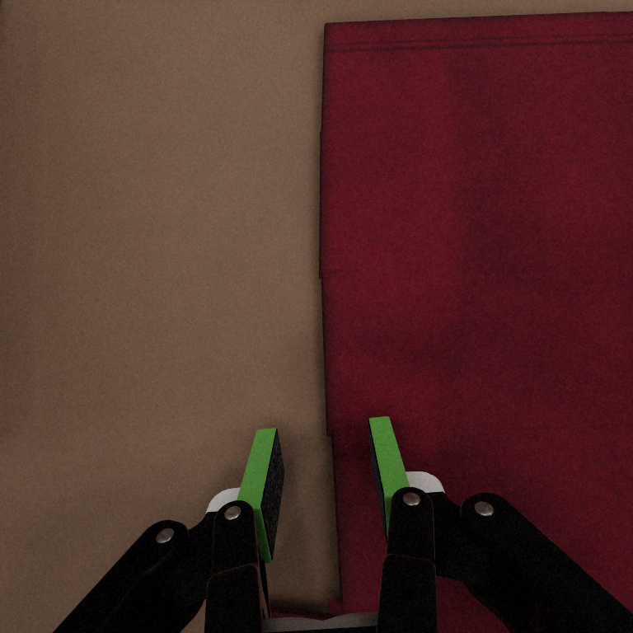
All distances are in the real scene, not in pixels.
Could you work out the distance between point (x=405, y=40) and point (x=349, y=398)? -> 7.4 inches.
From the camera, how far is point (x=355, y=278)? -> 6.9 inches.
Camera-to-point (x=335, y=292) range? -> 6.9 inches.
Estimate how far from the lens point (x=405, y=40) is. -> 7.7 inches.
Based on this photo, what's the distance between point (x=355, y=278) and point (x=58, y=539)? -> 7.2 inches.
Estimate how far from the lens point (x=349, y=398) is. -> 6.6 inches.
At what distance from the camera does point (x=446, y=448) appear? -> 6.3 inches.
